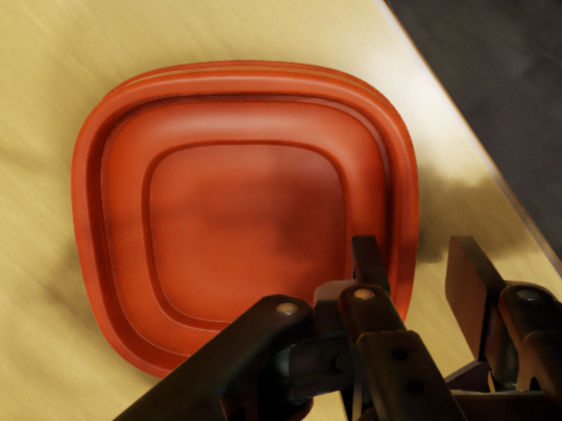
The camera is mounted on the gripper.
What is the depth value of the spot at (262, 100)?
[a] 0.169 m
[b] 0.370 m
[a]
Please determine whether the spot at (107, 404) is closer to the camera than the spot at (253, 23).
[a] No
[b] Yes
[a]
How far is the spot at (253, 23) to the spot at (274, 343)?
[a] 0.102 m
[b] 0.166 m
[a]
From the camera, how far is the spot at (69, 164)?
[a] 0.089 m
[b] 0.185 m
[b]
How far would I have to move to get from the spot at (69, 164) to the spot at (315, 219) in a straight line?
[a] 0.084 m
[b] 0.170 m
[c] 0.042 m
[a]
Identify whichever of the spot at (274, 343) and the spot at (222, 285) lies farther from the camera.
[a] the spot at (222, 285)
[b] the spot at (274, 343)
[a]
